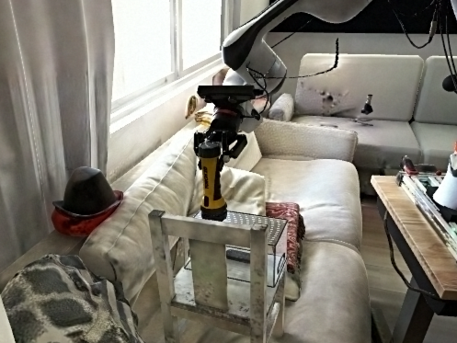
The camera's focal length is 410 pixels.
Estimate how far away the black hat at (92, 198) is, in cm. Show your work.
Actual size ~ 14.3 cm
Edges: (68, 181), (108, 209)
Size in pixels = sqrt((108 - 68)**2 + (209 - 181)**2) = 49 px
Depth = focal length * actual size / size in pixels = 410 * 14.3 / 49 = 119.7 cm
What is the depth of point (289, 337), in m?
1.24
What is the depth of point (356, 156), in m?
2.64
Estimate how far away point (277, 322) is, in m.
1.24
